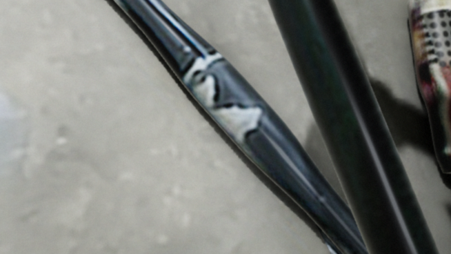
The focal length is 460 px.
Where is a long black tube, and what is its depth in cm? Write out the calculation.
Location: (243, 101)
Edges: (236, 145), (274, 111)
Size in pixels = √((274 − 236)² + (145 − 111)²) = 51 px
Real size ≈ 3.0 cm
Depth = focal length × real size ÷ size in pixels = 460 × 3.0 ÷ 51 = 27.1 cm
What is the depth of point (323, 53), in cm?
15.5
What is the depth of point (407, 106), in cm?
31.8
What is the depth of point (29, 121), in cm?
26.4
